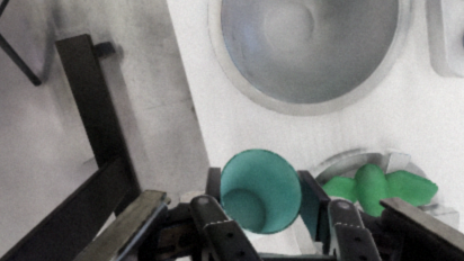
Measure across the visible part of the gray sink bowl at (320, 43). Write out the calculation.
True span ~ 16.5 cm
Edges: (207, 9), (412, 9)
Apparent span = 412 - 207 = 205 px
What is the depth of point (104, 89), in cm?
58.9
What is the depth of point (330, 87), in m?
0.256
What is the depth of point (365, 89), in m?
0.233
